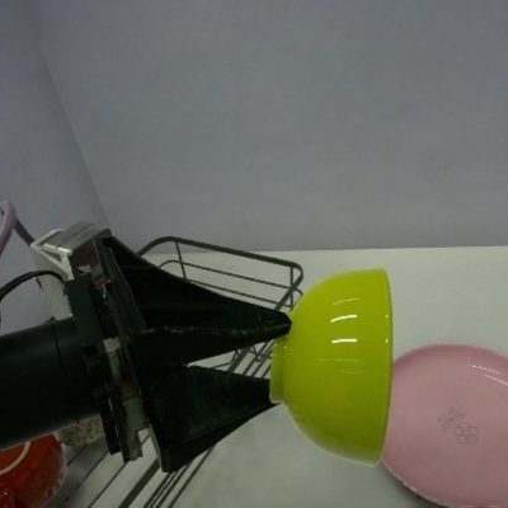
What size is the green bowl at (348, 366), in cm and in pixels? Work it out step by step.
Physical size ~ 9.5 cm
Opposite edges: (331, 275), (331, 455)
Size in pixels = 455 - 275 = 180 px
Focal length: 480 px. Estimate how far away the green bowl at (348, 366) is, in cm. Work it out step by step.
Depth = focal length * physical size / size in pixels = 480 * 9.5 / 180 = 25.3 cm
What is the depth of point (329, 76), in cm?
67.4
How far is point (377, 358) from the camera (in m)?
0.23
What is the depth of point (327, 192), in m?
0.78
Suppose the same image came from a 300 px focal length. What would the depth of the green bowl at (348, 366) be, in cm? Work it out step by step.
Depth = focal length * physical size / size in pixels = 300 * 9.5 / 180 = 15.8 cm
